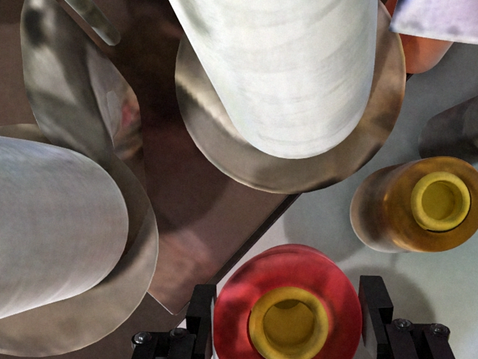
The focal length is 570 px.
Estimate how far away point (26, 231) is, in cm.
15.9
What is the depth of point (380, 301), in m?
0.179
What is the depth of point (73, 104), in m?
0.249
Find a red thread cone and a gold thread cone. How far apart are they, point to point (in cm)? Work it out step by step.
Red thread cone: pixel (294, 283), depth ≈ 17.4 cm
Gold thread cone: pixel (385, 209), depth ≈ 24.9 cm
Offset across the image ≈ 5.0 cm
Depth offset = 24.9 − 17.4 = 7.5 cm
Total distance = √(offset across the image² + depth offset²) = √(5.0² + 7.5²) = 9.0 cm
